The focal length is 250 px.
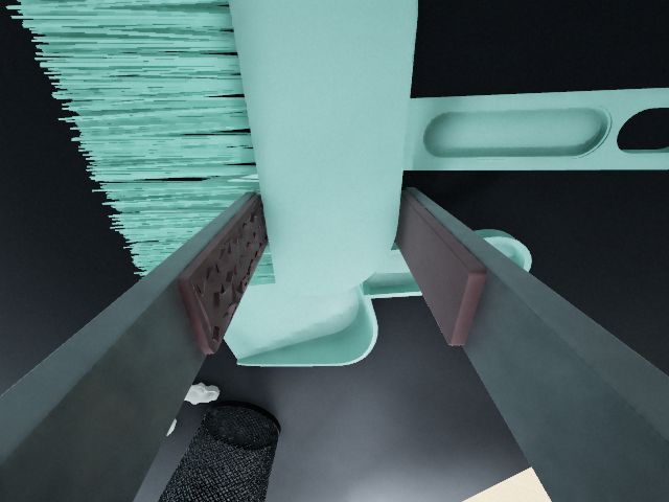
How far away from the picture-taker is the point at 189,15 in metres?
0.070

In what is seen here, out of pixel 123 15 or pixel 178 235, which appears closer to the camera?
pixel 123 15

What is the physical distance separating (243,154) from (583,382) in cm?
9.5

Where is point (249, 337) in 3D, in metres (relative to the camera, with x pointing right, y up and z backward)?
(-0.071, -0.072, -0.211)

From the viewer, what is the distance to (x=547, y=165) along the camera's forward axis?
2.86 inches

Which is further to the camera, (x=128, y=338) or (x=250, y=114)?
(x=250, y=114)

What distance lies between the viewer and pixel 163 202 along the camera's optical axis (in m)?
0.096

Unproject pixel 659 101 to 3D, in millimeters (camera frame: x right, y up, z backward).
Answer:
(81, 37, -63)

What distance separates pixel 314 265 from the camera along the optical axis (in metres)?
0.098

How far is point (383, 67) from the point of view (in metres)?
0.066

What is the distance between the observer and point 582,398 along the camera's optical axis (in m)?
0.028

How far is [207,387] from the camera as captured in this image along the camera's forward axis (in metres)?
0.245

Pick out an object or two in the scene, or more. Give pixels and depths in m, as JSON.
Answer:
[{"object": "black mesh waste bin", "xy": [227, 406], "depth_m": 0.253}, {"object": "white paper scrap", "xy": [193, 393], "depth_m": 0.243}, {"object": "green hand brush", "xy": [335, 211], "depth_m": 0.087}]

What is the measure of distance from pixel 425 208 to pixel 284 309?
0.149m

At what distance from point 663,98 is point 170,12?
0.130 m

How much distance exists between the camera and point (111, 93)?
0.083 metres

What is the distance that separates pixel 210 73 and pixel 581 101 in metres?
0.103
